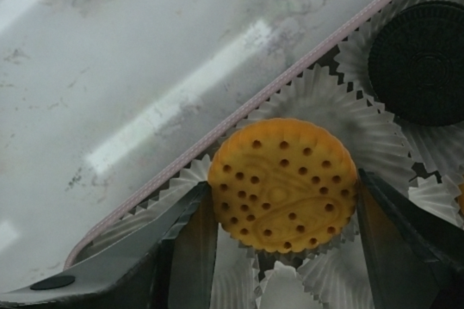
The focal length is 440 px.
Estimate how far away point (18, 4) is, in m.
0.20
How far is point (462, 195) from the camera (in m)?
0.18
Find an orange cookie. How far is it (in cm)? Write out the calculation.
Location: (284, 177)
Edges: (212, 199), (356, 170)
Size in the image = √((356 - 212)² + (199 - 170)²) = 147 px
True size ≈ 4.5 cm
Depth = focal length × true size / size in the image = 440 × 4.5 / 147 = 13.5 cm
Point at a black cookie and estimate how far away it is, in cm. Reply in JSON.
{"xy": [454, 65], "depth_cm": 15.7}
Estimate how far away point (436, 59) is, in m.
0.16
